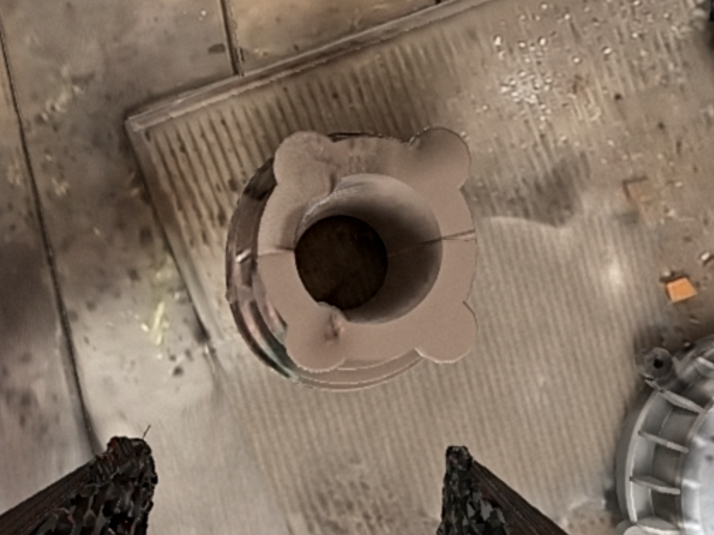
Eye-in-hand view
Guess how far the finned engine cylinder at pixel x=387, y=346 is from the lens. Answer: Seen from the camera, the finned engine cylinder at pixel x=387, y=346 lies at a depth of 7.6 in.
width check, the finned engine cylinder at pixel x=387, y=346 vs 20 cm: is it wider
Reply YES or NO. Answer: NO.
